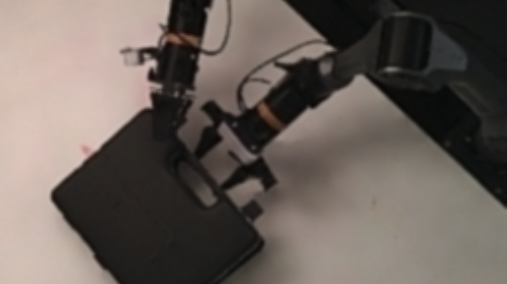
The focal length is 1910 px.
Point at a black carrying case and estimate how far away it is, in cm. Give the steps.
Pixel: (103, 194)
Opposite edges: (100, 265), (210, 173)
Apparent size = √((210 − 100)² + (265 − 173)²) = 143 px
Physical size ≈ 21.8 cm
Depth = focal length × physical size ÷ apparent size = 1910 × 21.8 ÷ 143 = 291.2 cm
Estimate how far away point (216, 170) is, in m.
3.002
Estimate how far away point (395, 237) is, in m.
2.936
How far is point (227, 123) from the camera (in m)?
2.835
